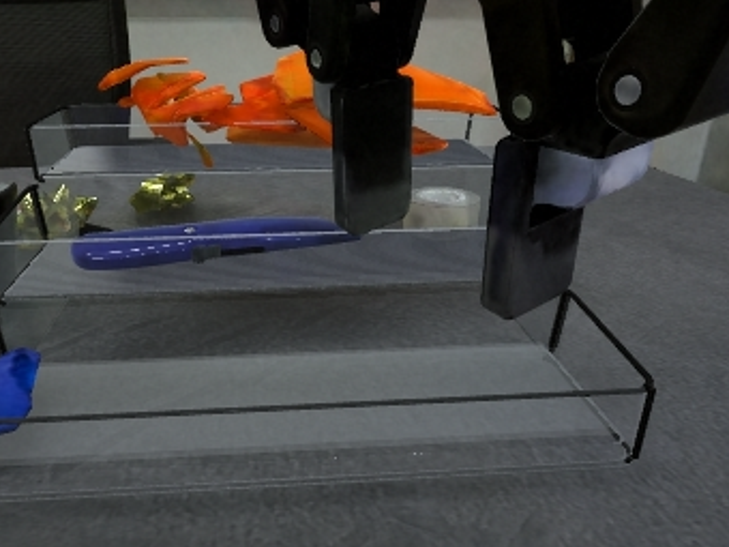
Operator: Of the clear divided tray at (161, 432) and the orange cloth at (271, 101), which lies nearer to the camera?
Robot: clear divided tray
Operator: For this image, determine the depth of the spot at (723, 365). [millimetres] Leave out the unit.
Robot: 315
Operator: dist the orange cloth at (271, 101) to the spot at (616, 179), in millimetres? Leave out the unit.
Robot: 269
